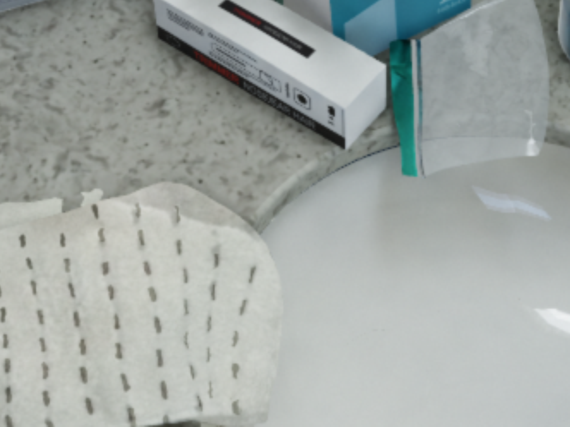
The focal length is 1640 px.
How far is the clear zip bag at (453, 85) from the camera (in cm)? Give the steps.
Physical size ~ 9.4 cm
Opposite edges: (393, 98), (547, 67)
Size in the image = sqrt((547 - 393)**2 + (98 - 67)**2) = 157 px
Distance = focal length * physical size / size in the image = 1640 * 9.4 / 157 = 98.2 cm
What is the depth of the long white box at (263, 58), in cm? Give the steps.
Physical size ~ 5.8 cm
Opposite edges: (245, 90), (291, 12)
Size in the image = sqrt((291 - 245)**2 + (90 - 12)**2) = 91 px
Distance = focal length * physical size / size in the image = 1640 * 5.8 / 91 = 104.5 cm
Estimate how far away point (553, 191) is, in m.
1.034
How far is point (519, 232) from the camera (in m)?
1.048
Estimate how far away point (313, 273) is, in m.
1.025
